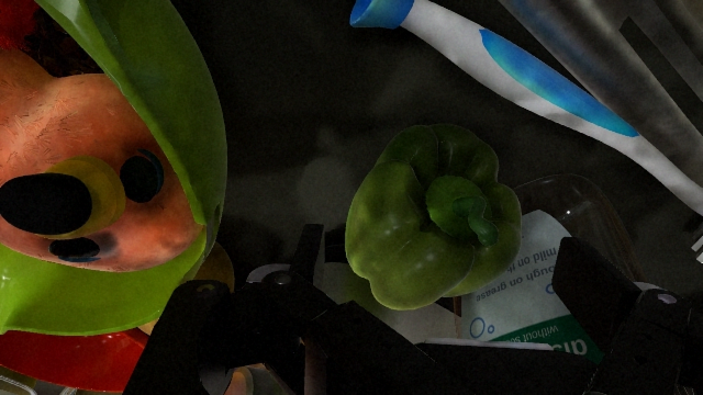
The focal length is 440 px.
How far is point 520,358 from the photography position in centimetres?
9.6

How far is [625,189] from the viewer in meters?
0.24

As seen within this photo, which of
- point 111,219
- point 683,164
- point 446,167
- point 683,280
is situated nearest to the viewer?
point 111,219

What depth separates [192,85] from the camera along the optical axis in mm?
126

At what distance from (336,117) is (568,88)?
10.1 centimetres

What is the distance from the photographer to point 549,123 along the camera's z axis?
0.21 metres

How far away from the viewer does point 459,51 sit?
16.3 cm

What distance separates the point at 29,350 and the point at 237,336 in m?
0.34

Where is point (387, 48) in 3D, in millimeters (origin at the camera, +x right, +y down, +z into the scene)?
(15, -63, 186)

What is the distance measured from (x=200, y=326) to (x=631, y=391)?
8.5cm

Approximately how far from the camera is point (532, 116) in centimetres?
20.8

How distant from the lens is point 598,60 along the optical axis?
181mm

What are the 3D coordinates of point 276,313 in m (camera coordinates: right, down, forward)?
(-0.018, 0.028, 0.108)

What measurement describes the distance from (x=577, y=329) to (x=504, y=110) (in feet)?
0.33

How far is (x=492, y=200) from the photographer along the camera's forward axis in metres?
0.19

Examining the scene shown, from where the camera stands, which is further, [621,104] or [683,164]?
[683,164]

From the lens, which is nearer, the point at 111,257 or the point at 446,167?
the point at 111,257

